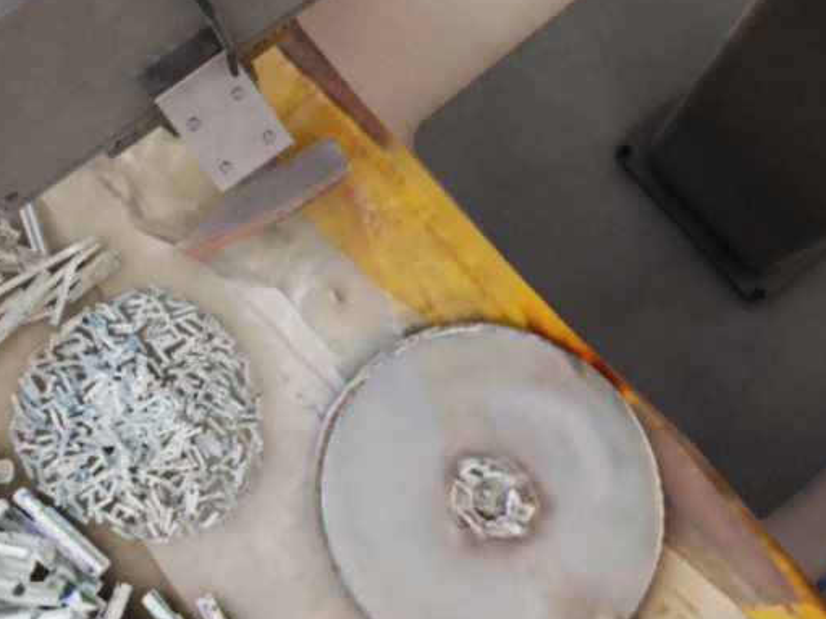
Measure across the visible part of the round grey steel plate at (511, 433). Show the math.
Real size ≈ 12.6 cm
Edges: (321, 504), (663, 504)
Size in the image = 663 - 321 = 342 px
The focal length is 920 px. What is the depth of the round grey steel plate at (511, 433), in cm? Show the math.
Distance from the camera = focal length × real size / size in the image = 920 × 12.6 / 342 = 33.9 cm
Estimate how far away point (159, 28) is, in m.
0.247
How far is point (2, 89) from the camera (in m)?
0.228
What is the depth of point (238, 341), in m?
0.373
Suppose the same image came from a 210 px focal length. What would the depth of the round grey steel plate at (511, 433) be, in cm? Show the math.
Distance from the camera = focal length × real size / size in the image = 210 × 12.6 / 342 = 7.7 cm
